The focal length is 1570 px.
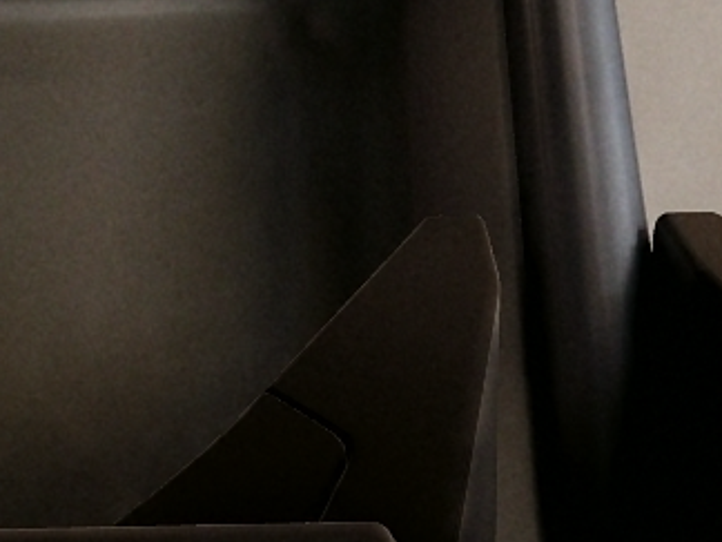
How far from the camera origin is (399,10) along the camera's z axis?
0.205 m

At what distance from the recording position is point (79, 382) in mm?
194

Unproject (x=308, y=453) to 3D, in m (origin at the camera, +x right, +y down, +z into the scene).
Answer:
(-0.002, 0.008, 0.070)

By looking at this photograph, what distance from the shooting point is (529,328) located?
0.106 metres

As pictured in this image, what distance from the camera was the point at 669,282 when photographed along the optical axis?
10.4cm

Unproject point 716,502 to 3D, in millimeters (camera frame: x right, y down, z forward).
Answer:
(21, 14, 96)

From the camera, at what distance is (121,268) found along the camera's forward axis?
20.2 centimetres

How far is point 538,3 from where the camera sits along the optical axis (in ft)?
0.387

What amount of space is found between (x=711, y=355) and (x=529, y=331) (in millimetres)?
15

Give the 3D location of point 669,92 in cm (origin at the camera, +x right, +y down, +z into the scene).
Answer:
(5.3, -3.1, 26.7)

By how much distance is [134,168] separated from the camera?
211 mm

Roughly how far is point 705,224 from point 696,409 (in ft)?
0.044

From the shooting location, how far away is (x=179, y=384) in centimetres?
19.3

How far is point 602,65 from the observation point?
4.57 inches
